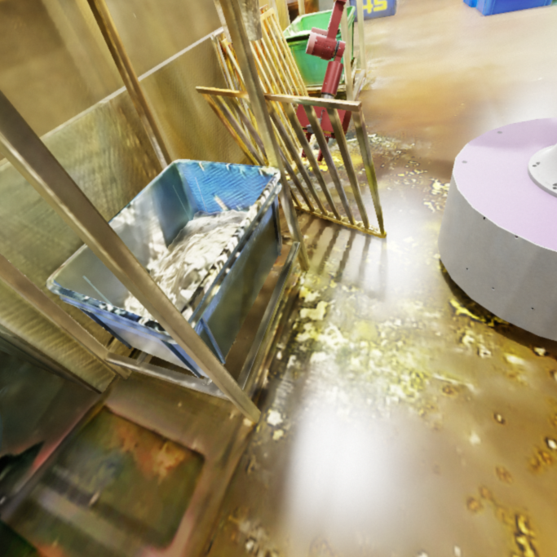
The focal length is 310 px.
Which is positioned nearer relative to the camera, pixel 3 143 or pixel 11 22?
pixel 3 143

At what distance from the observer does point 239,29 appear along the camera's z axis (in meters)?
0.534

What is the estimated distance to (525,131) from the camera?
816 millimetres

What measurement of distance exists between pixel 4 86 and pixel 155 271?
1.651 feet

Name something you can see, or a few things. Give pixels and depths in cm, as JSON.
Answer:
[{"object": "yellow slatted rack", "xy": [302, 99], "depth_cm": 60.2}]

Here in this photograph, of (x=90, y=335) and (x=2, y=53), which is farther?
(x=90, y=335)

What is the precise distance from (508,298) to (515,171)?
30.0cm

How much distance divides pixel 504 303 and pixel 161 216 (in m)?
0.888

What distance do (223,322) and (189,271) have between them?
0.138 m

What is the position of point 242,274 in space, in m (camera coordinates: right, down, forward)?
(-0.087, -0.019, 0.728)

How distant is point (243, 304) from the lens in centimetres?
78.3

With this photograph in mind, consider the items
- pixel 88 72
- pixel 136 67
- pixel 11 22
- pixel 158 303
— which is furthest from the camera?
pixel 136 67

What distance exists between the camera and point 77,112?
68.7 centimetres

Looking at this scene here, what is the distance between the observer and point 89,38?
668 millimetres

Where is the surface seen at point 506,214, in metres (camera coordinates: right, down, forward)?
(0.473, -0.143, 0.654)

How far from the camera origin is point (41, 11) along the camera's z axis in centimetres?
57.1

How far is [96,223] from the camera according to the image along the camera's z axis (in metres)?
0.333

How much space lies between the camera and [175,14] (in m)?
0.881
